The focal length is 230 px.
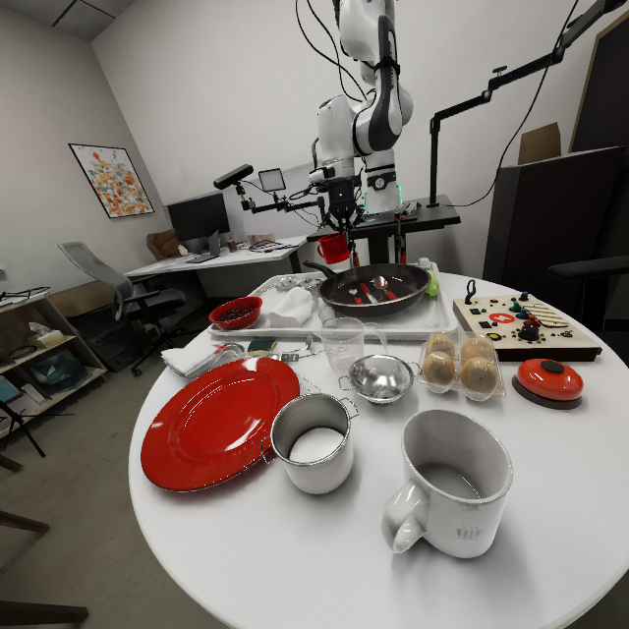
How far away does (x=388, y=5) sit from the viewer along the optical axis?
2.135 ft

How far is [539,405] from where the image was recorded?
0.310m

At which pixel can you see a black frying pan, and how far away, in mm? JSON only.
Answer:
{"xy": [331, 291], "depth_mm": 753}

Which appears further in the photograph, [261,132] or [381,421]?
[261,132]

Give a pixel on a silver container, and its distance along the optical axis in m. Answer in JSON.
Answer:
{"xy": [322, 428], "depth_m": 0.342}

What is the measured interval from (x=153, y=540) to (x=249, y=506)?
110 millimetres

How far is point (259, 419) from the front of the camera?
14.88 inches

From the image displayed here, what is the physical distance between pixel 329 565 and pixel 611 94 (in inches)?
81.08

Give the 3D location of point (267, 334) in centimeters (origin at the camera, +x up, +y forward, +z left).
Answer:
(-5.3, 60.8, 12.3)

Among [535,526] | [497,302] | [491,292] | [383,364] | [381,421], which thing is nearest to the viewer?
[535,526]

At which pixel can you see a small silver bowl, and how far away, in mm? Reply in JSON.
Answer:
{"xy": [383, 371], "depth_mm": 399}

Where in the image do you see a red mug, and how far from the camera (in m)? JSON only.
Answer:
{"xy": [335, 252], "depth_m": 0.710}

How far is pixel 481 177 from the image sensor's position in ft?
5.253

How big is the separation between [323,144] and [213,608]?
32.19 inches

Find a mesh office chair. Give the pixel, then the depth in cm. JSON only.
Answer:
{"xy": [155, 305], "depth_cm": 182.0}

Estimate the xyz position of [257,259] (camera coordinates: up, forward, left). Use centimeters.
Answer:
(39.1, 164.9, 41.2)

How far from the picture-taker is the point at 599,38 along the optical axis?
115.4cm

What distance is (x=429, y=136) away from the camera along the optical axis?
62.68 inches

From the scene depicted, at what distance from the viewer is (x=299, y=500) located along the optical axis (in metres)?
0.267

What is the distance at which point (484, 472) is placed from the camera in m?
0.221

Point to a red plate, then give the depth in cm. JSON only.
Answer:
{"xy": [198, 432], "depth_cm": 37.8}

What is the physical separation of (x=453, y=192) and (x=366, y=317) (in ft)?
5.575

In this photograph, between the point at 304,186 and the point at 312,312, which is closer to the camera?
the point at 312,312
